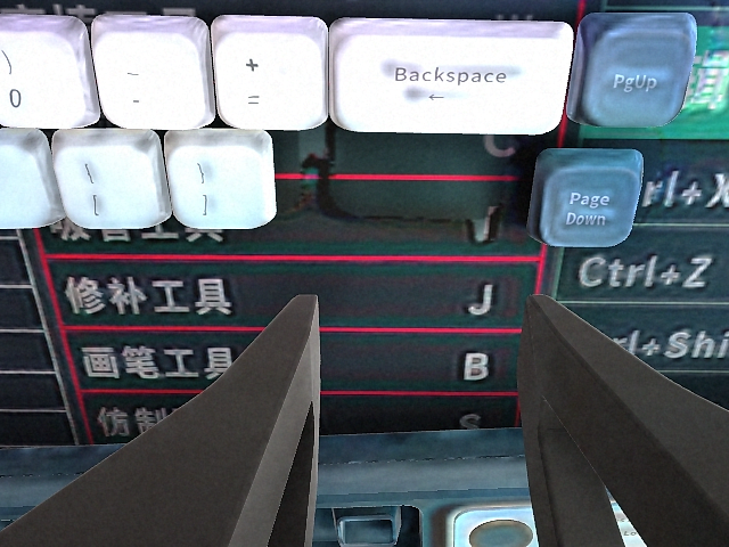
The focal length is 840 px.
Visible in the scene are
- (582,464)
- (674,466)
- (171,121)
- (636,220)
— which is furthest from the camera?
(636,220)

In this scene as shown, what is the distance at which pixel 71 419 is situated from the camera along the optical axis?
0.593ft

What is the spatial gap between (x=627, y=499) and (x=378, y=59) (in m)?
0.074

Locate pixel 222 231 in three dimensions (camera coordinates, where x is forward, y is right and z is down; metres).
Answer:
(0.153, -0.026, -0.008)

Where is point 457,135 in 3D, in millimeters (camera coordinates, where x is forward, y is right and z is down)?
(141, 16, -23)

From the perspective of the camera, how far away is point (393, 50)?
12.1 cm

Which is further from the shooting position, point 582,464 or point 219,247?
point 219,247

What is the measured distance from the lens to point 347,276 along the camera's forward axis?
0.520 feet

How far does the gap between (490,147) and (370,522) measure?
76 mm

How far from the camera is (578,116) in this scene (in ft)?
0.421

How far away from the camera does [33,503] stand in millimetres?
151

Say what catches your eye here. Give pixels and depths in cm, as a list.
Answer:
- backspace keycap (468, 94): 12.5 cm

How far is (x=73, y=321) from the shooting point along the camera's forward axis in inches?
6.50

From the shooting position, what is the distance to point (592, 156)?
0.438 feet

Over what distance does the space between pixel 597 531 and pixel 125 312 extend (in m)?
0.102

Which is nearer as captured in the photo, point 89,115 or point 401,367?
point 89,115

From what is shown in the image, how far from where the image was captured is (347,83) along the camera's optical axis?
12.4 centimetres
